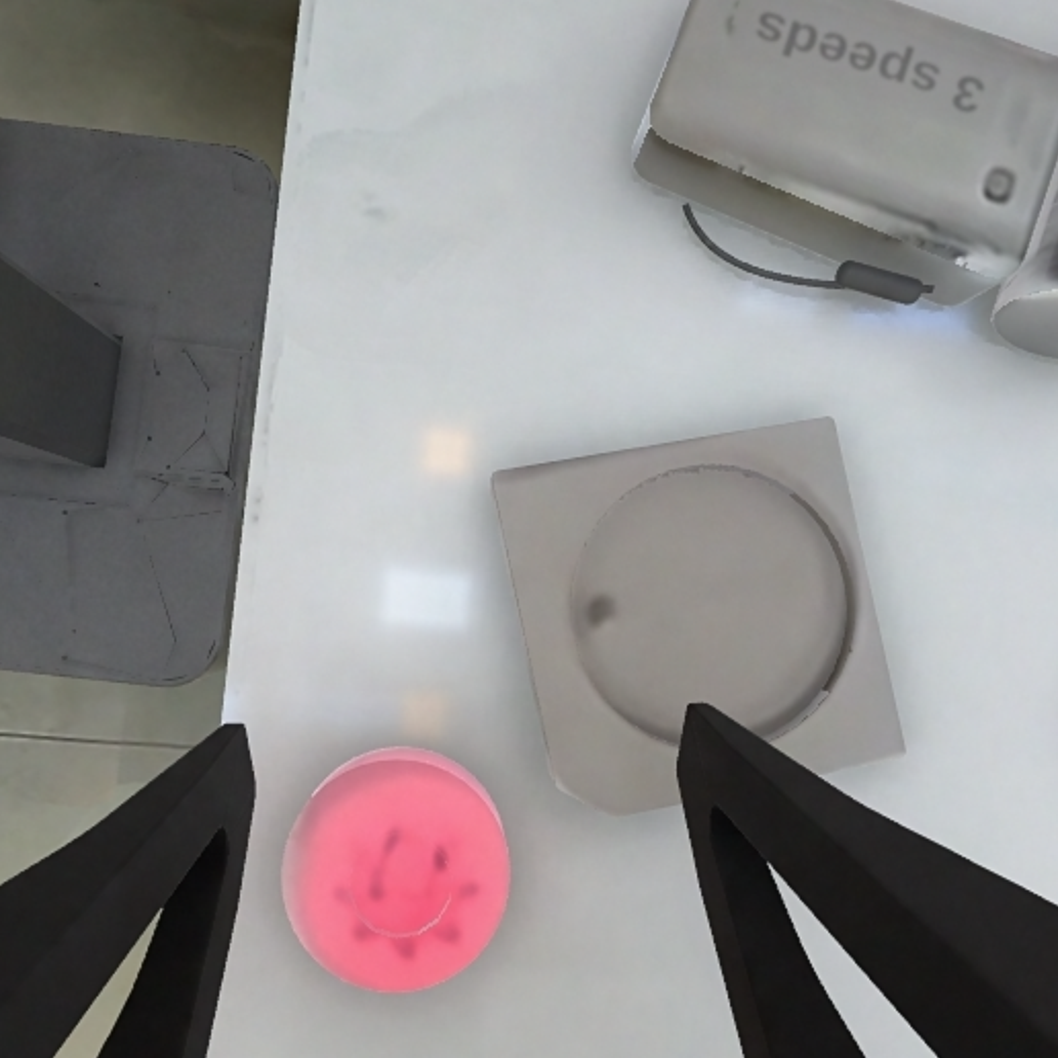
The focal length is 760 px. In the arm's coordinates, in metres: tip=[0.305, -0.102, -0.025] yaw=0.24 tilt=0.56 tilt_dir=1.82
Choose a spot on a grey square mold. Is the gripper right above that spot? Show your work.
Grey square mold: pixel (683, 622)
Where the gripper would land: (461, 690)
Error right in the image ≈ 0.050 m
Error up in the image ≈ 0.016 m
Image right, in the arm's axes = (cos(yaw), sin(yaw)) = (cos(0.24), sin(0.24)) = (0.971, 0.238)
Image up, in the arm's axes = (-sin(yaw), cos(yaw)) = (-0.238, 0.971)
Move = error right * image right + error up * image up = 0.050 * (0.971, 0.238) + 0.016 * (-0.238, 0.971) = (0.045, 0.027) m
Goal = tip + move = (0.305, -0.102) + (0.045, 0.027) = (0.350, -0.075) m
Length of the move = sqrt(0.045^2 + 0.027^2) = 0.052 m
Lined up (within 0.02 m)? 0.052 >= 0.02, so no
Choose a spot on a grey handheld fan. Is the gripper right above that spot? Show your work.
Grey handheld fan: pixel (774, 66)
Where the gripper would land: (461, 690)
Error right in the image ≈ 0.069 m
Error up in the image ≈ 0.136 m
Image right, in the arm's axes = (cos(yaw), sin(yaw)) = (cos(0.24), sin(0.24)) = (0.971, 0.238)
Image up, in the arm's axes = (-sin(yaw), cos(yaw)) = (-0.238, 0.971)
Move = error right * image right + error up * image up = 0.069 * (0.971, 0.238) + 0.136 * (-0.238, 0.971) = (0.035, 0.148) m
Goal = tip + move = (0.305, -0.102) + (0.035, 0.148) = (0.340, 0.046) m
Length of the move = sqrt(0.035^2 + 0.148^2) = 0.152 m
Lined up (within 0.02 m)? 0.152 >= 0.02, so no
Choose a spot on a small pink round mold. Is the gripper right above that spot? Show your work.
Small pink round mold: pixel (404, 872)
Where the gripper would land: (461, 690)
Error right in the image ≈ -0.012 m
Error up in the image ≈ -0.037 m
Image right, in the arm's axes = (cos(yaw), sin(yaw)) = (cos(0.24), sin(0.24)) = (0.971, 0.238)
Image up, in the arm's axes = (-sin(yaw), cos(yaw)) = (-0.238, 0.971)
Move = error right * image right + error up * image up = -0.012 * (0.971, 0.238) + (-0.037) * (-0.238, 0.971) = (-0.003, -0.039) m
Goal = tip + move = (0.305, -0.102) + (-0.003, -0.039) = (0.302, -0.141) m
Length of the move = sqrt((-0.003)^2 + (-0.039)^2) = 0.039 m
Lined up (within 0.02 m)? 0.039 >= 0.02, so no
